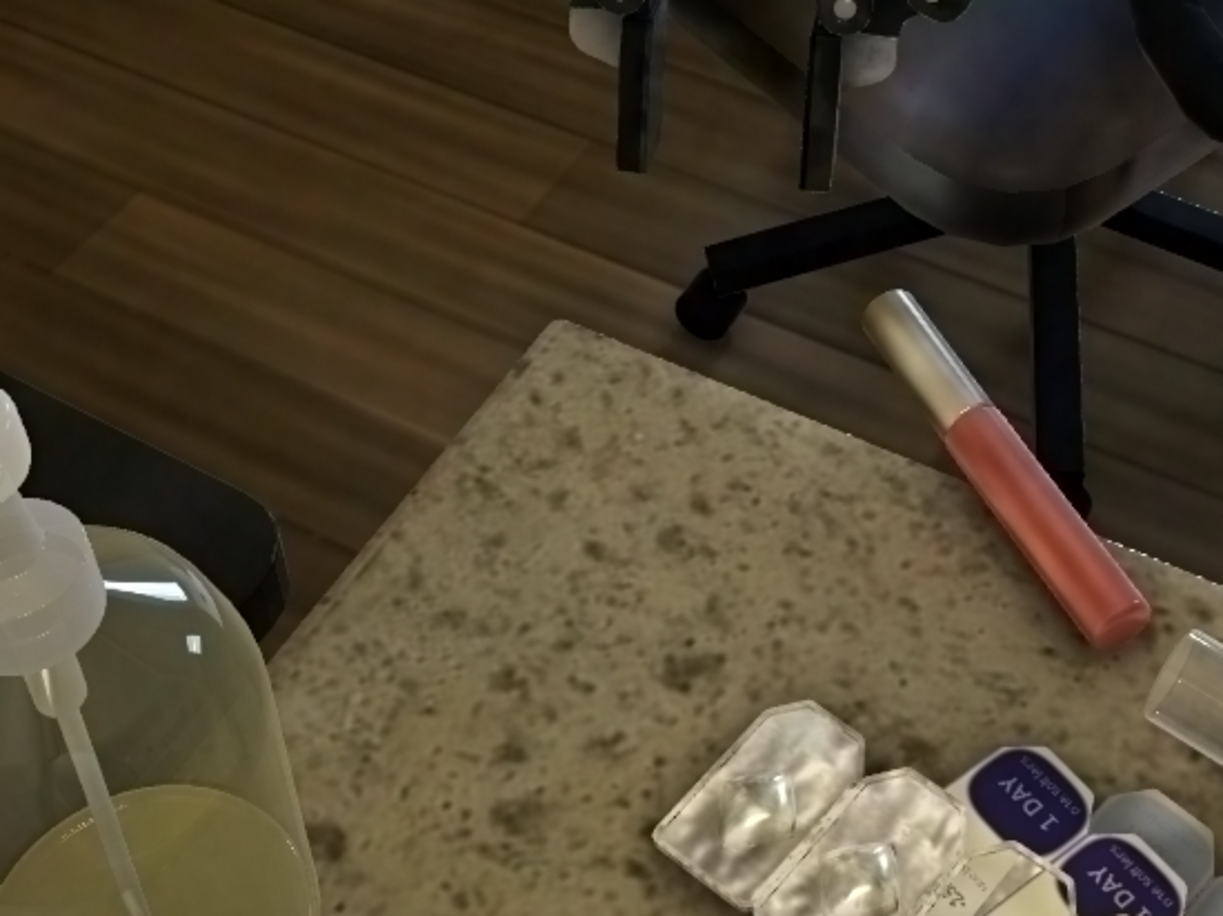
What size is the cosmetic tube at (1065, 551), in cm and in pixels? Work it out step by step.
Real size ≈ 7.4 cm
Endpoints: (962, 415), (1131, 639)
Size in pixels = sqrt((1131 - 962)^2 + (639 - 415)^2) = 281 px
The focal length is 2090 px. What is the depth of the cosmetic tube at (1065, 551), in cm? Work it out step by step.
Depth = focal length * real size / size in pixels = 2090 * 7.4 / 281 = 55.0 cm
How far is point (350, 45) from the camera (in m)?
2.05
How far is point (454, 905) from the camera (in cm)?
47.8
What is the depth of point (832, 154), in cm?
46.1
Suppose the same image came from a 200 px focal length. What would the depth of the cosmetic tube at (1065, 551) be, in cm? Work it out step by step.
Depth = focal length * real size / size in pixels = 200 * 7.4 / 281 = 5.3 cm
